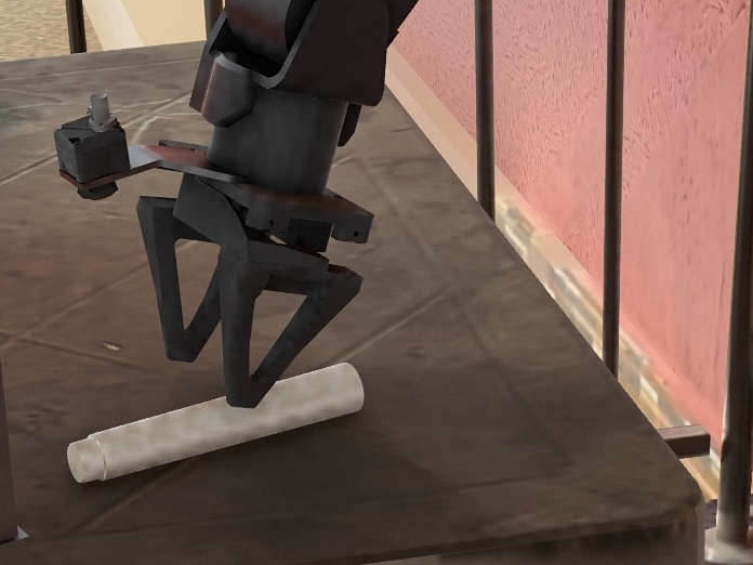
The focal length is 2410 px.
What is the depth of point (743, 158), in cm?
221.1
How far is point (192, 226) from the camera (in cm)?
109.2
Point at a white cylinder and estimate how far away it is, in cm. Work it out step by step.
Position in the image: (218, 433)
Edges: (69, 464), (362, 383)
Size in the image = √((362 − 69)² + (464 − 383)²) = 304 px
Physical size ≈ 15.0 cm
Distance = focal length × physical size ÷ size in the image = 2410 × 15.0 ÷ 304 = 118.9 cm
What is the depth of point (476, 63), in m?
2.138
